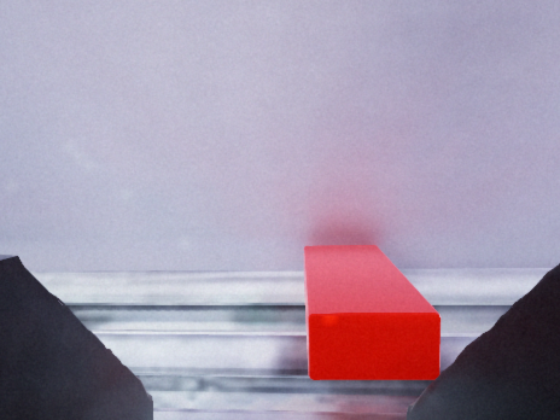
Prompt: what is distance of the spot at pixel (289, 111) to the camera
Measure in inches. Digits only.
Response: 5.0

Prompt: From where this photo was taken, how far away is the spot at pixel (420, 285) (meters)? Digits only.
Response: 0.164

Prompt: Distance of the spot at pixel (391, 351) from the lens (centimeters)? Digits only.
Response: 9.0

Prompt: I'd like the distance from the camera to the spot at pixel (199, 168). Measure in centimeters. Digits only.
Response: 14.2

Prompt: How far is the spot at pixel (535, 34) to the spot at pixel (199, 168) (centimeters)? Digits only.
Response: 9.3

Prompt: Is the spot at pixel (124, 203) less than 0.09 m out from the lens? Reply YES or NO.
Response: NO.

